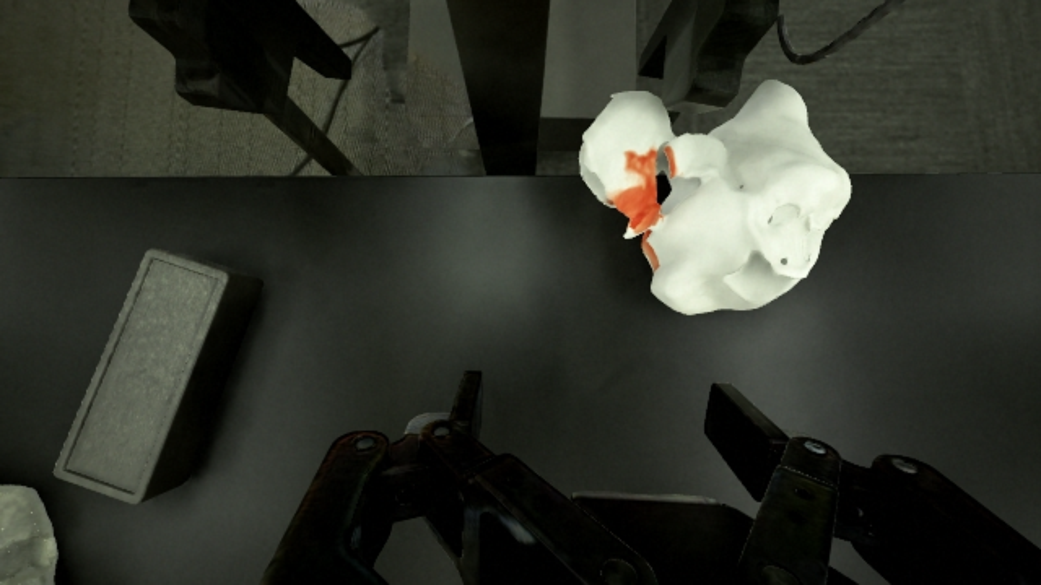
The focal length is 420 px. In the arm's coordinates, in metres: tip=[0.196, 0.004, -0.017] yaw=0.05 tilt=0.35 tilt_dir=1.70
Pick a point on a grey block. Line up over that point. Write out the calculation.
Grey block: at (148, 355)
Going straight down, the gripper lands at: (570, 370)
Gap right in the picture ≈ -0.223 m
Gap up in the picture ≈ -0.002 m
Picture right, in the arm's axes = (cos(yaw), sin(yaw)) = (cos(0.05), sin(0.05)) = (0.999, 0.050)
Picture up, in the arm's axes = (-sin(yaw), cos(yaw)) = (-0.050, 0.999)
Move = gap right × picture right + gap up × picture up = -0.223 × (0.999, 0.050) + (-0.002) × (-0.050, 0.999) = (-0.223, -0.013) m
Target = tip + move = (0.196, 0.004) + (-0.223, -0.013) = (-0.027, -0.009) m
Length of the move = √((-0.223)² + (-0.013)²) = 0.223 m
Lined up before moving (within 0.02 m)? 0.223 ≥ 0.02, so no
